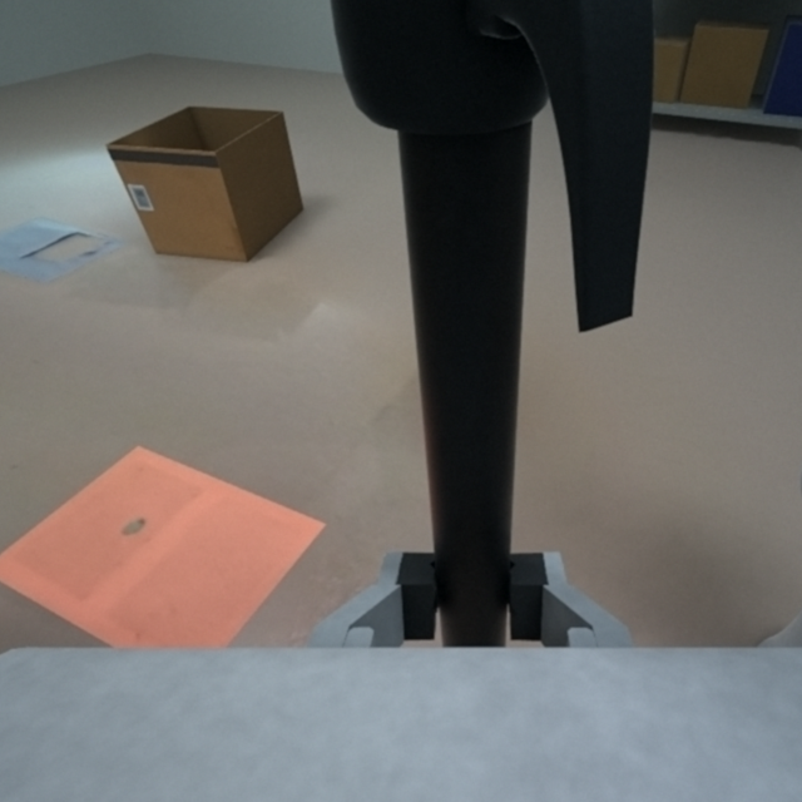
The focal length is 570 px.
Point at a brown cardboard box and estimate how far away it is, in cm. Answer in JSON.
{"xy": [213, 191], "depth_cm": 147.4}
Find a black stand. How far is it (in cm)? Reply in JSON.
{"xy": [459, 88], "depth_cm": 7.0}
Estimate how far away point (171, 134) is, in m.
1.660
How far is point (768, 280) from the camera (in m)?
1.532
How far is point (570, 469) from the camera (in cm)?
101.8
